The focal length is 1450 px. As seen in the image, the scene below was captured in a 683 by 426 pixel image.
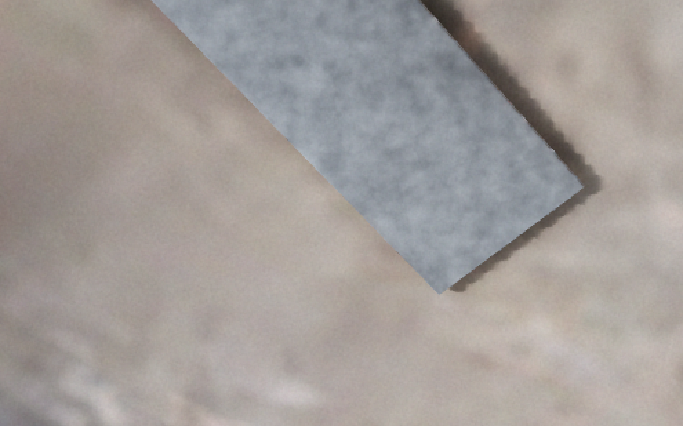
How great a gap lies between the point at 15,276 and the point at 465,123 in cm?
6.6

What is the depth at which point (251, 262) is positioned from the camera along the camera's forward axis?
0.660 feet

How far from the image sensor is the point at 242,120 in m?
0.192

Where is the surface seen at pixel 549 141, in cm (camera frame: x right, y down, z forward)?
(2.8, -0.9, 19.3)

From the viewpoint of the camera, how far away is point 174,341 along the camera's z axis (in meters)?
0.207

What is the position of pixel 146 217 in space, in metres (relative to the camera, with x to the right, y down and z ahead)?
(-0.027, 0.001, 0.198)

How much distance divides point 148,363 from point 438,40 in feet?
0.210

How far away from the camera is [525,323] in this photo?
20.5cm

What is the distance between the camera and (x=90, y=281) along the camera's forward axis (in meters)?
0.203

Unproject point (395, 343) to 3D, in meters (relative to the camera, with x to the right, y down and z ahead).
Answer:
(0.008, 0.019, 0.206)

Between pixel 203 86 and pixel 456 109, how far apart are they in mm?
33

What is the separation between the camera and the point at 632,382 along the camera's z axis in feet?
0.684

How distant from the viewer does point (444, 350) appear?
207 mm

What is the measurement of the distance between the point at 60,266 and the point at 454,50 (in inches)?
2.48

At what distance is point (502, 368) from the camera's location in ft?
0.682

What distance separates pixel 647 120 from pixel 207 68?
0.190 feet

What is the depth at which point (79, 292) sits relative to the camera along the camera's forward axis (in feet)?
0.668
